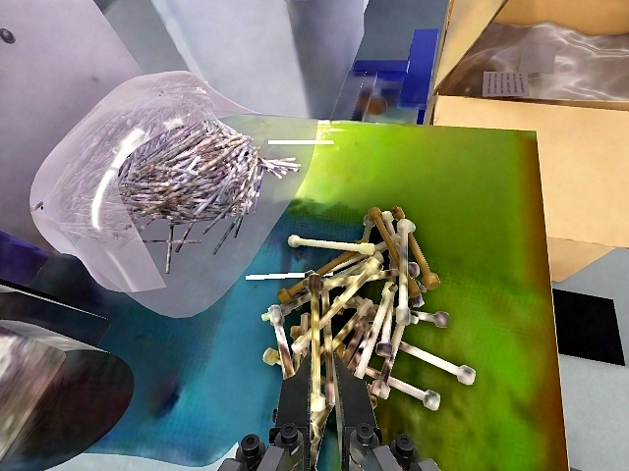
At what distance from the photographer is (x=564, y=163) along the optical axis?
41.5 centimetres

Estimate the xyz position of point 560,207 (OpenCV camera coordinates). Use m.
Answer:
(0.330, -0.038, 0.384)

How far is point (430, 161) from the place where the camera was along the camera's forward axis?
28.9cm

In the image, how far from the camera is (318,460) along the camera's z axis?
0.18 meters

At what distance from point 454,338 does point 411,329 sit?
0.03 m

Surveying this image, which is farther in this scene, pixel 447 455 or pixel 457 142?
pixel 457 142

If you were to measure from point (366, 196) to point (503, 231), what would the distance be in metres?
0.12

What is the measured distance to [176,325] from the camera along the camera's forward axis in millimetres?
248

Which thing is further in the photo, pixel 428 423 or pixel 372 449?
pixel 428 423

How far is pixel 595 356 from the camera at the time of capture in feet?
2.82

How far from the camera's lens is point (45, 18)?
27.6 centimetres

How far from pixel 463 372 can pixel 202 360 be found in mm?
191

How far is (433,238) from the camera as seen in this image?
0.812ft

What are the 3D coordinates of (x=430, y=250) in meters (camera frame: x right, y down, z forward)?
(0.099, 0.013, 0.243)

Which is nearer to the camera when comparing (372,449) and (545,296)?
(372,449)

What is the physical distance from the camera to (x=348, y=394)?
0.12 meters

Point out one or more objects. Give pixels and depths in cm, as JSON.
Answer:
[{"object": "brown knobbed rod", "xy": [377, 214], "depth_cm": 23.8}]

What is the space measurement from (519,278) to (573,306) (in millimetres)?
1013
